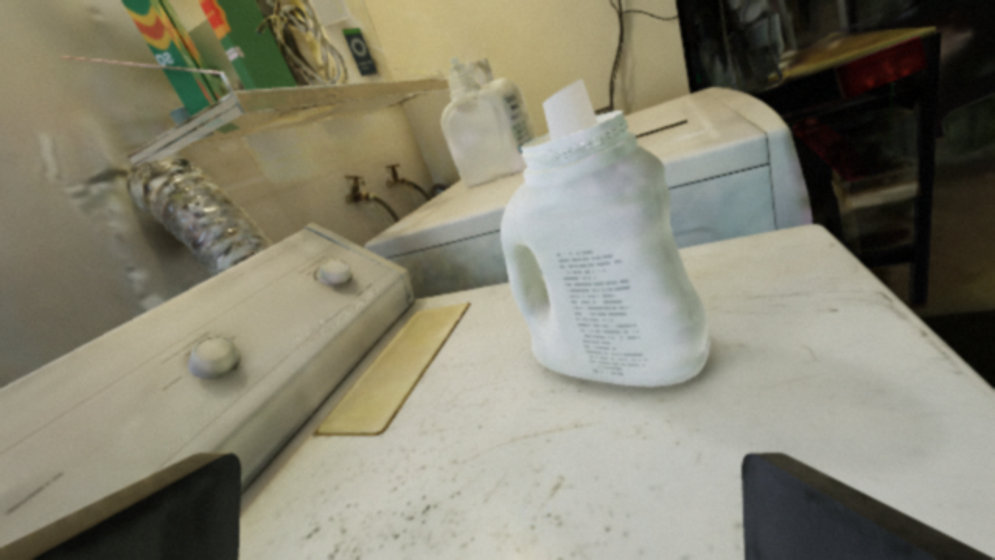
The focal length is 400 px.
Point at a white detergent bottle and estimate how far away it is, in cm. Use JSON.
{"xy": [602, 210], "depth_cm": 23.6}
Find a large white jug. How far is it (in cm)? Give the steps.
Position in the image: (488, 147)
Endpoints: (466, 60), (503, 178)
Size in pixels = √((503 − 466)² + (178 − 60)²) = 124 px
Real size ≈ 26.5 cm
Distance = focal length × real size / size in pixels = 400 × 26.5 / 124 = 85.5 cm
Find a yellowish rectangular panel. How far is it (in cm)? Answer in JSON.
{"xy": [373, 389], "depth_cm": 42.7}
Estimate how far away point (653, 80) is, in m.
1.144
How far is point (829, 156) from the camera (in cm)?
128.8
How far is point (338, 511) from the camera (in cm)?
29.8
